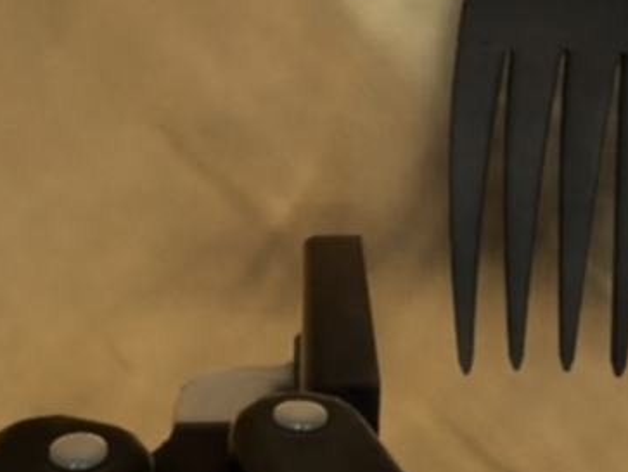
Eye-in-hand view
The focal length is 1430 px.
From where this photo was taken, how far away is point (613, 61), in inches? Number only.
6.4
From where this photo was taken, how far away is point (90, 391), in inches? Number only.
7.4
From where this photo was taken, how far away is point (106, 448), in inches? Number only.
4.6
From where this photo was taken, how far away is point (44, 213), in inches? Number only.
6.8
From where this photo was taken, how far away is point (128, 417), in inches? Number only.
7.5
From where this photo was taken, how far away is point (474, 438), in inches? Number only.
7.6
